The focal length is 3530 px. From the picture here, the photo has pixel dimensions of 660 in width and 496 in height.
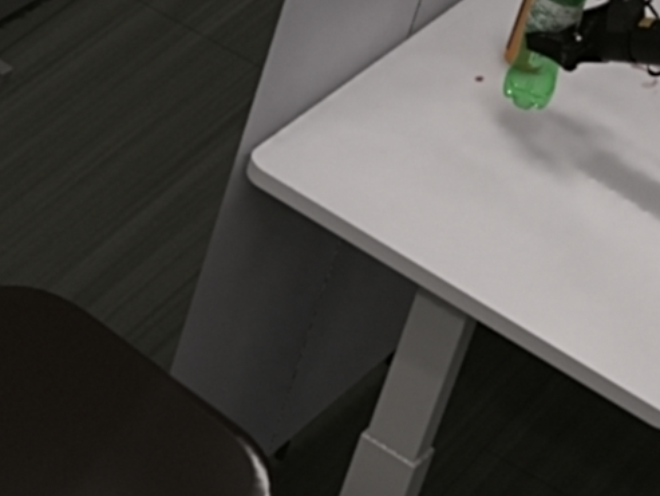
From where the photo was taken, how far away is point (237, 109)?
18.016 ft

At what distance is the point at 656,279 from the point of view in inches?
162.07

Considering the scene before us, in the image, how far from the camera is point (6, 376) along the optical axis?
4.119 meters

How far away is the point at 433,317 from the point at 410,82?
12.64 inches

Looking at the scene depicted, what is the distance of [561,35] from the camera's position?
414.0 centimetres

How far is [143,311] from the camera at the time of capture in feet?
16.522

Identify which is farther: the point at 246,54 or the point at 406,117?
the point at 246,54

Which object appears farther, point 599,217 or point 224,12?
point 224,12

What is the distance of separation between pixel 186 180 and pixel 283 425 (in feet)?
2.092

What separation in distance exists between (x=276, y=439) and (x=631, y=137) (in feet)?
2.466

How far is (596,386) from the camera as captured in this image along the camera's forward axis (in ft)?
12.979

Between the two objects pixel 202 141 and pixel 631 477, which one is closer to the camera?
pixel 631 477

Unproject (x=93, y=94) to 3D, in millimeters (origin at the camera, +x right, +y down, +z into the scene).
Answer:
(-363, -235, 5421)

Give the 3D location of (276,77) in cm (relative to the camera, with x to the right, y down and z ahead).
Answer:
(-6.2, -19.6, 406.1)

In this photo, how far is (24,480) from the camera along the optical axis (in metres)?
4.006

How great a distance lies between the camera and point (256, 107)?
4.057 m

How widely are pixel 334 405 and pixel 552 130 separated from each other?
814 millimetres
